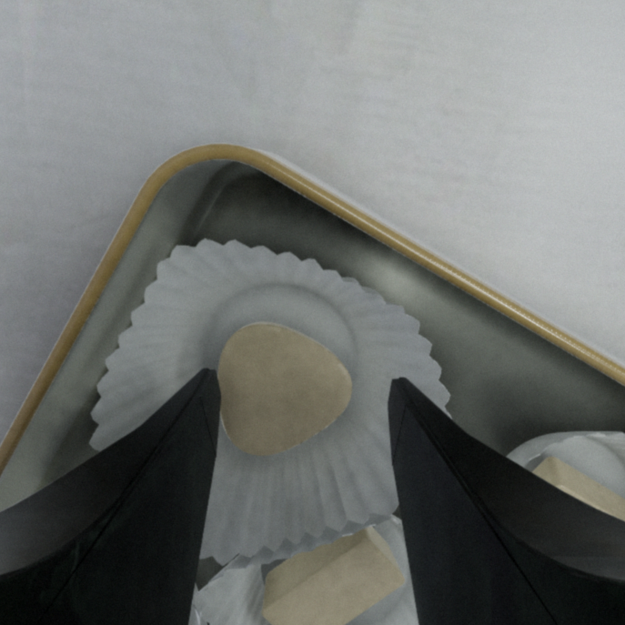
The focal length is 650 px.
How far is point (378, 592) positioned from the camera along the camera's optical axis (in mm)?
178

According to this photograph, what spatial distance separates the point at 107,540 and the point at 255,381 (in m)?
0.083

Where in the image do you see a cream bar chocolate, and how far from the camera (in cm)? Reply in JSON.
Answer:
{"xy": [353, 581], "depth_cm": 17.6}

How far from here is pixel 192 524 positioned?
0.121m

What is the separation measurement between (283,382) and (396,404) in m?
0.035

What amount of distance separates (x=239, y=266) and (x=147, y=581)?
7.6 cm

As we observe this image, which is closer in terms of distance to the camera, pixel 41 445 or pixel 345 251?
pixel 41 445

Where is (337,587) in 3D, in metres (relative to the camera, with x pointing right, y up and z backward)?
(0.007, -0.072, -0.176)

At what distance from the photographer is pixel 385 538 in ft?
0.625

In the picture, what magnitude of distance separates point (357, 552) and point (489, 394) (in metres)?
0.055

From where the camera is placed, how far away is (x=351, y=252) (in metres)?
0.174

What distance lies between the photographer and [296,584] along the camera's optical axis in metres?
0.175

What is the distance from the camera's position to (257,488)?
16.7 cm

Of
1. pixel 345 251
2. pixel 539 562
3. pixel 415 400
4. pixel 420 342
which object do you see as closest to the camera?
pixel 539 562

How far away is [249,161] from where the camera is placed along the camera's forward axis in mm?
108

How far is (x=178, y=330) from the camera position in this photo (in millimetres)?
166

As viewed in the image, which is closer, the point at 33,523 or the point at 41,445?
the point at 33,523

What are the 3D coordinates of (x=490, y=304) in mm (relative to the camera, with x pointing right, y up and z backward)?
(31, 2, -113)
